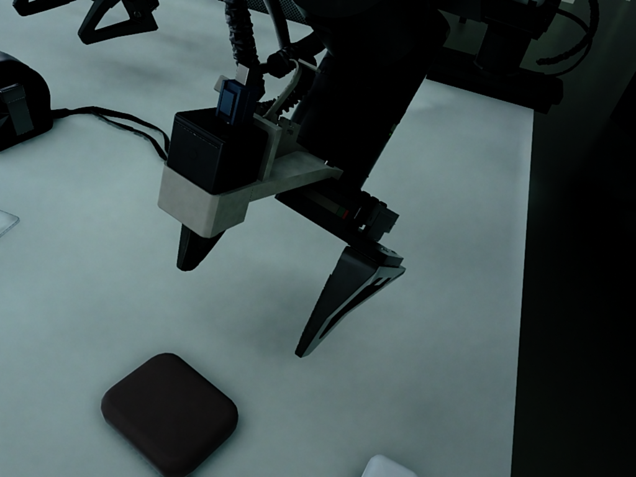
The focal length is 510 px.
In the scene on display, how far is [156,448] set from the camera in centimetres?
30.1

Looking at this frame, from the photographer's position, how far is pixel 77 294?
1.313ft

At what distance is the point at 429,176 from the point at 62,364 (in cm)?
41.0

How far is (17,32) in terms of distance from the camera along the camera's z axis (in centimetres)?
69.0

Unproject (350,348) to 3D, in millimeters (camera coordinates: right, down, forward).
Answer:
(26, 86, 397)

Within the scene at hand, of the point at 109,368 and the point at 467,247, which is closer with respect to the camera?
the point at 109,368

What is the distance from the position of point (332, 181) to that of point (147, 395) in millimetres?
185

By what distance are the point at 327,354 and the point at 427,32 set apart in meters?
0.24

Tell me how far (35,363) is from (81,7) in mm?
627

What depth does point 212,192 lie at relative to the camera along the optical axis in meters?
0.20

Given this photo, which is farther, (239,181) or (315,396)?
(315,396)

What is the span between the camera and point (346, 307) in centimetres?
30.2

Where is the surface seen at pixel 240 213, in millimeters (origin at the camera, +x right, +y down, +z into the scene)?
(-35, -11, 226)

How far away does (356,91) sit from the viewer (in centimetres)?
26.9

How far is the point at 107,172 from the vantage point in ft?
1.67

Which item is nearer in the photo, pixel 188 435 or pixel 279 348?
pixel 188 435

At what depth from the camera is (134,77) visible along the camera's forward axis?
0.65 meters

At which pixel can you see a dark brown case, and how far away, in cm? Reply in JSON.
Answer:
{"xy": [194, 425], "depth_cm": 31.4}
